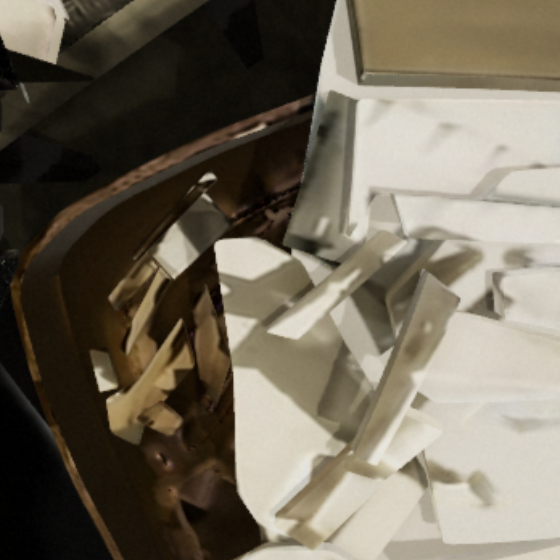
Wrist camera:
**Check whether the distance from the camera to the spot at pixel (84,480) exceeds 20 cm.**
yep

**How far from the camera would you say the spot at pixel (335,28) is, in cm? No need to be exact. Number only.**
29

**Please determine how far apart the tan rectangular block seen at (493,15) and the spot at pixel (335,28) are. Report lengths in cm. No need to be exact. Number only.**
8

**in the picture how much farther away the spot at pixel (366,486) is than the spot at pixel (543,68)
Report lengths in cm. No need to be exact. Number only.**
4

